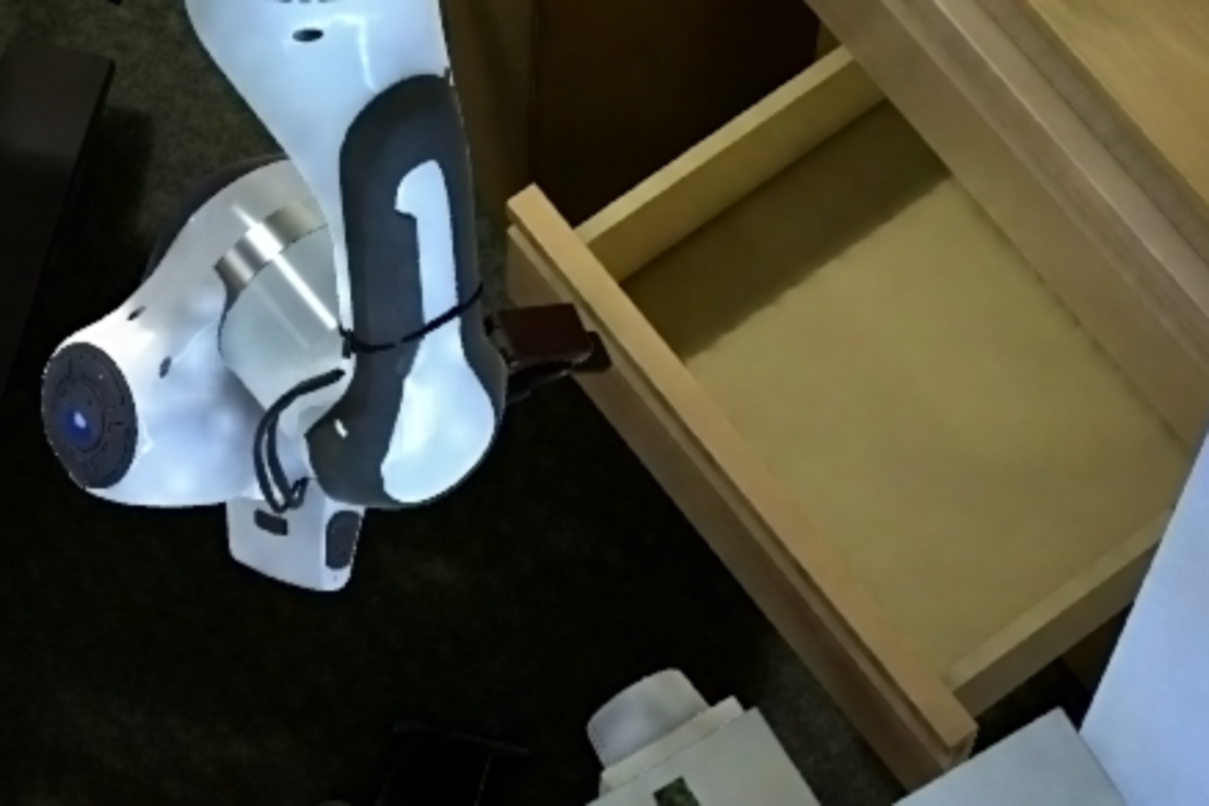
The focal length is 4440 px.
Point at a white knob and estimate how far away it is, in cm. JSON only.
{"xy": [630, 708], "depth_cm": 225.6}
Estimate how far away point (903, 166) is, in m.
2.57
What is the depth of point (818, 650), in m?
2.43
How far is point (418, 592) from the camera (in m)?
2.92
